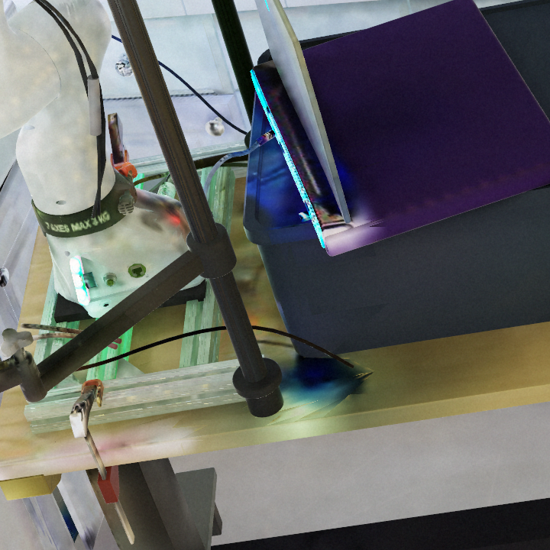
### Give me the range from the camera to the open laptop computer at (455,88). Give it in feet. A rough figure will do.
8

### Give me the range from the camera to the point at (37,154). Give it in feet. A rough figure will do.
8

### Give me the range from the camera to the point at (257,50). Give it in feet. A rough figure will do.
10

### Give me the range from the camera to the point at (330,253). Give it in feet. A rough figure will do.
7

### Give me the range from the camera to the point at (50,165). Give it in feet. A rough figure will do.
8

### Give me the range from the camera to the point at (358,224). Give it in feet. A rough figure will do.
7

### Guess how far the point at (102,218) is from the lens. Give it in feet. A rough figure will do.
8

